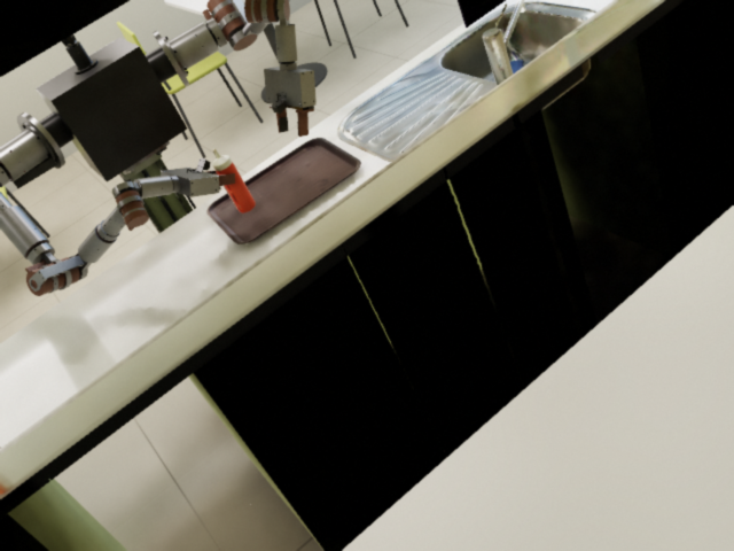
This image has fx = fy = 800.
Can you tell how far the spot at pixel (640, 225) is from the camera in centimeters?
Maybe 285 centimetres.
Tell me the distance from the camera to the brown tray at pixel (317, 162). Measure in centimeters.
It's roughly 234 centimetres from the lens.
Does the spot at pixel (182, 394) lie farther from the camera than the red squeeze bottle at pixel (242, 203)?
yes
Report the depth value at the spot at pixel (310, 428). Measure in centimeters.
Its depth is about 216 centimetres.
